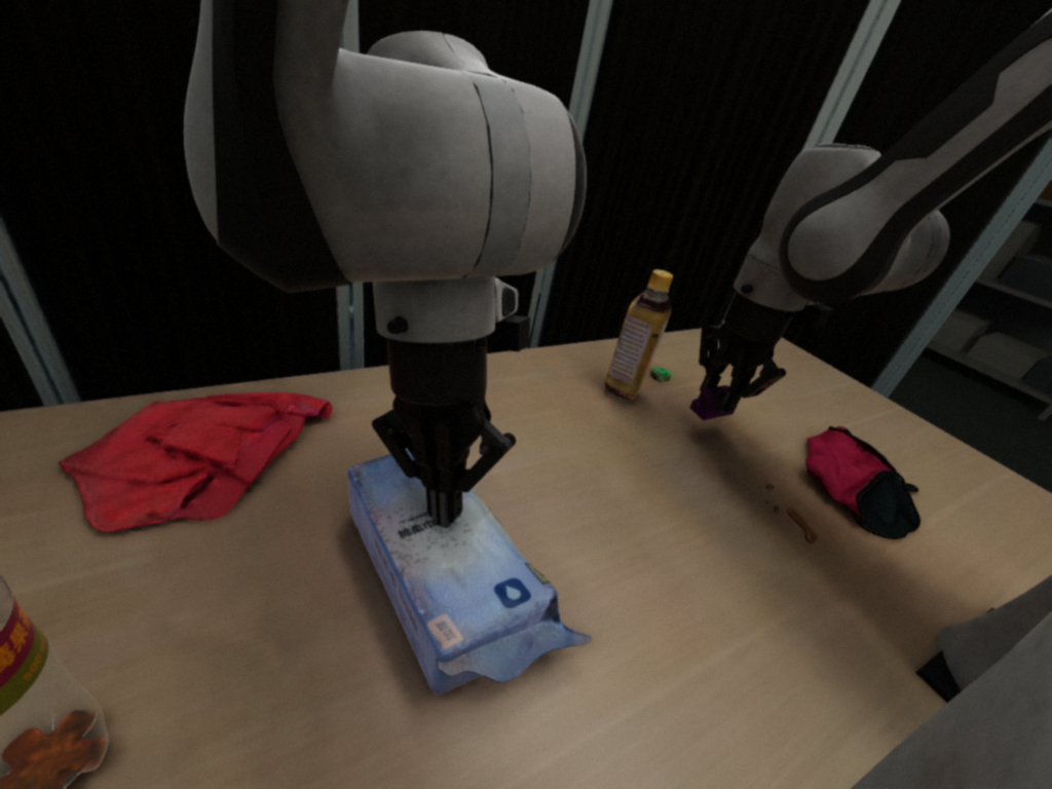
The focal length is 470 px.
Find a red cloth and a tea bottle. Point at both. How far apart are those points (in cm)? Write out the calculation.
Red cloth: at (196, 438), depth ~ 49.4 cm
Tea bottle: at (641, 323), depth ~ 68.6 cm
Difference across the image ~ 53.9 cm
Depth difference = 68.6 - 49.4 = 19.2 cm
Straight-line distance = sqrt(difference across the image**2 + depth difference**2) = sqrt(53.9**2 + 19.2**2) = 57.2 cm
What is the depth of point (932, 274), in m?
1.157
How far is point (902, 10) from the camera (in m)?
0.861
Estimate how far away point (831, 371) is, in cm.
99.2
